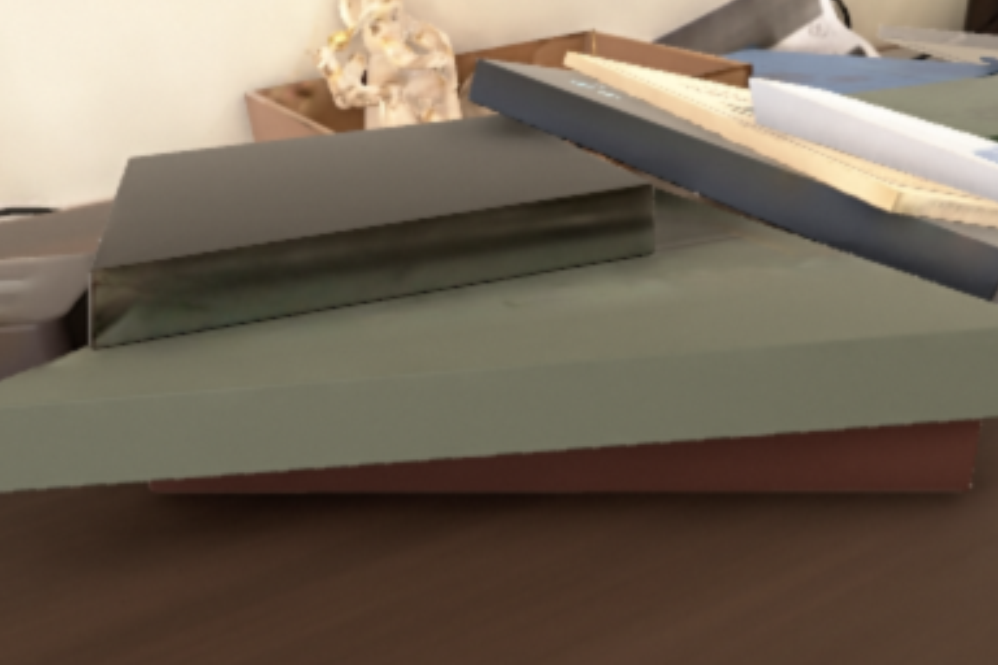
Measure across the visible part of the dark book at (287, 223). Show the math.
Actual span ≈ 16.7 cm
Opposite edges: (93, 256), (621, 168)
Span in pixels = sqrt((621 - 93)^2 + (256 - 168)^2) = 535 px
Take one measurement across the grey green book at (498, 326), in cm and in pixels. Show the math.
Actual span ≈ 24.1 cm
Opposite edges: (47, 361), (961, 292)
Span in pixels = sqrt((961 - 47)^2 + (361 - 292)^2) = 917 px
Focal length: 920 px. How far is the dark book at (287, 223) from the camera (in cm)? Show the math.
Distance from the camera = focal length * actual span / span in pixels = 920 * 16.7 / 535 = 28.7 cm
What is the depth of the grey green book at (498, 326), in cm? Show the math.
Distance from the camera = focal length * actual span / span in pixels = 920 * 24.1 / 917 = 24.2 cm
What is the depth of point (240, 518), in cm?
26.1
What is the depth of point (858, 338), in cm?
21.8
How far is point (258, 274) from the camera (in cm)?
26.0
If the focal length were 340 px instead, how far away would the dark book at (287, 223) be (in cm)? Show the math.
Distance from the camera = focal length * actual span / span in pixels = 340 * 16.7 / 535 = 10.6 cm
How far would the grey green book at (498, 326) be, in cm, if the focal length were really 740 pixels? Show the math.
Distance from the camera = focal length * actual span / span in pixels = 740 * 24.1 / 917 = 19.4 cm
